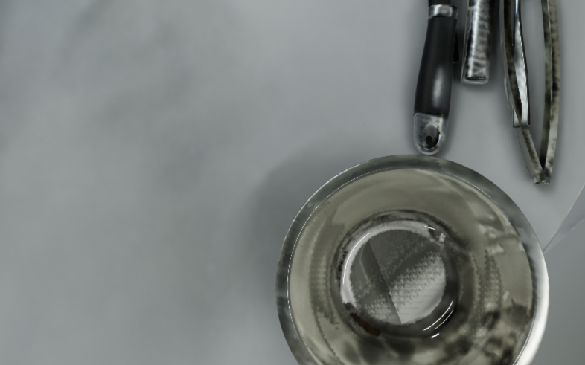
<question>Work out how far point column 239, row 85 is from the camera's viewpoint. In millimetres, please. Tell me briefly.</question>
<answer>Looks like 480mm.</answer>
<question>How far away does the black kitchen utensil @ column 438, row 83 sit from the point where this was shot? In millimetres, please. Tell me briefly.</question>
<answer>I'd say 431mm.</answer>
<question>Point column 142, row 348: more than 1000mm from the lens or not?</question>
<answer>no</answer>
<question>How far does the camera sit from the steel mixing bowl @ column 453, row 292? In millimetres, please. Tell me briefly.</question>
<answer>It's roughly 439mm from the lens.</answer>
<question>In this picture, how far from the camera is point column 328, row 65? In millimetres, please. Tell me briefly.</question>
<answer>471mm or so.</answer>
